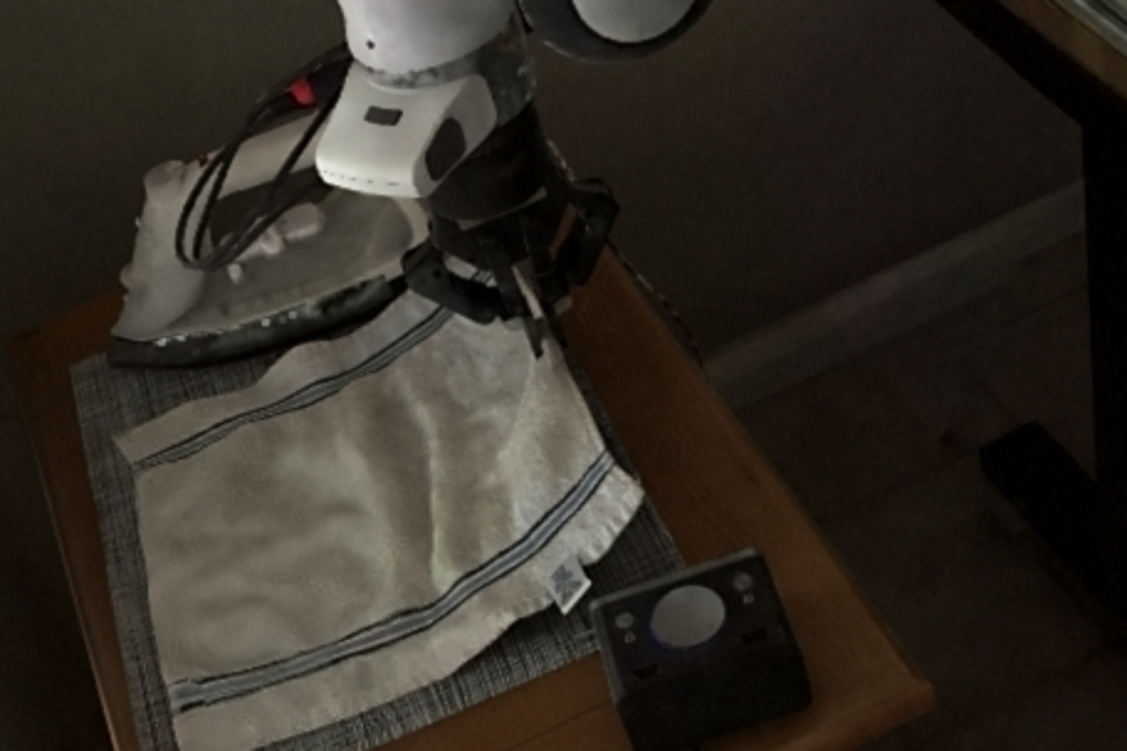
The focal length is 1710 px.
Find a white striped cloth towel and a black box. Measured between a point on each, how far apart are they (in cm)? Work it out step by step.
White striped cloth towel: at (352, 515), depth ≈ 106.7 cm
Black box: at (675, 675), depth ≈ 86.7 cm
Difference in the image plane ≈ 22.2 cm
Depth difference = 106.7 − 86.7 = 20.0 cm
Distance = √(difference in the image plane² + depth difference²) = √(22.2² + 20.0²) = 29.9 cm
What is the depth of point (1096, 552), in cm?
160.4
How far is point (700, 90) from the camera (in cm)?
171.2
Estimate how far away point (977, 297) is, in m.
2.007
